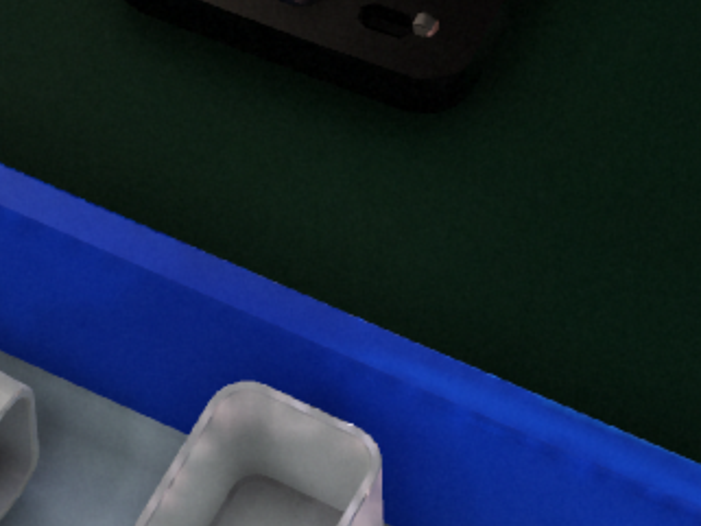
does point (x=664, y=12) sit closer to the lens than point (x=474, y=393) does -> No
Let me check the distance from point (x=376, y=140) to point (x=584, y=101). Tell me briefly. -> 1.5 in
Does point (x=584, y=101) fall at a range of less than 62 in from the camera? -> Yes
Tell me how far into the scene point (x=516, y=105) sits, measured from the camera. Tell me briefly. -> It's 26.1 in away.
